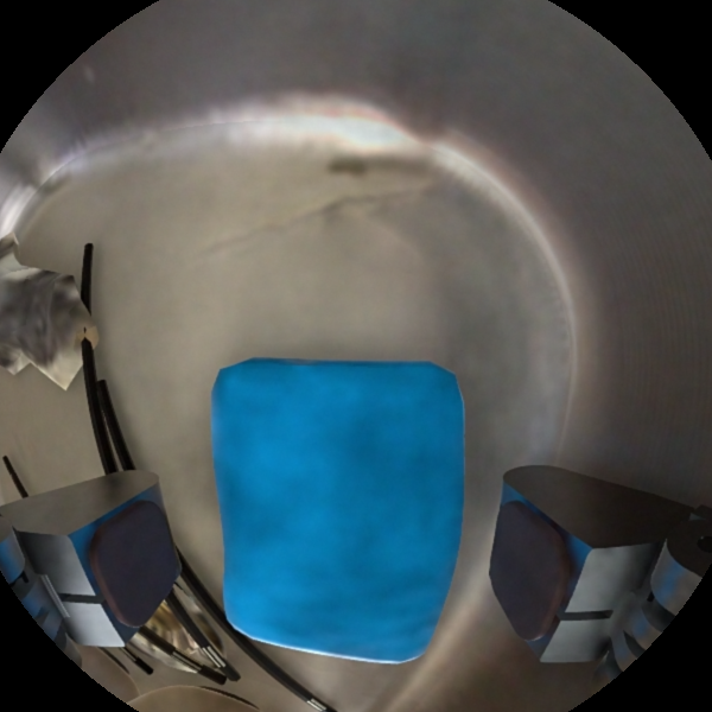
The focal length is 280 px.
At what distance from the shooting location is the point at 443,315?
9.2cm

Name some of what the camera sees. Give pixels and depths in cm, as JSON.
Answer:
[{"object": "dark chopstick", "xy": [237, 637], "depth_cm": 7.3}, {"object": "dark grey crumpled scrap", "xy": [46, 324], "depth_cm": 7.2}, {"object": "blue sponge", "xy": [299, 539], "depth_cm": 6.2}]

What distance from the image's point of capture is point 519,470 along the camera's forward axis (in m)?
0.067

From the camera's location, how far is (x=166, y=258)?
90 millimetres

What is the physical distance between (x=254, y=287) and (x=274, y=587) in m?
0.097

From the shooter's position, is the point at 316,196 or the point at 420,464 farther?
the point at 316,196

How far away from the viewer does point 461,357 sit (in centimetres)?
9.1

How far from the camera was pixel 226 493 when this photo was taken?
0.063 meters

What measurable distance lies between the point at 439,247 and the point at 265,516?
10.0 cm

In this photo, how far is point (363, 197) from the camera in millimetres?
92

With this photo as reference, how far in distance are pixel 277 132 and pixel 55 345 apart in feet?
0.435

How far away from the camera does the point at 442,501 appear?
62 mm

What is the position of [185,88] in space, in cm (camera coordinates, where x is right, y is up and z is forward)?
(-6.6, 10.6, 6.0)

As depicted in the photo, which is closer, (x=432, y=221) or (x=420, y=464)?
(x=420, y=464)

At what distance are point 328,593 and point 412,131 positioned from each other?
153 millimetres

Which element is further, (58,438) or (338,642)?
(58,438)

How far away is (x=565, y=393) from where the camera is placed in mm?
78

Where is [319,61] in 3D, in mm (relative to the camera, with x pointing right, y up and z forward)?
(-11, 95, 55)
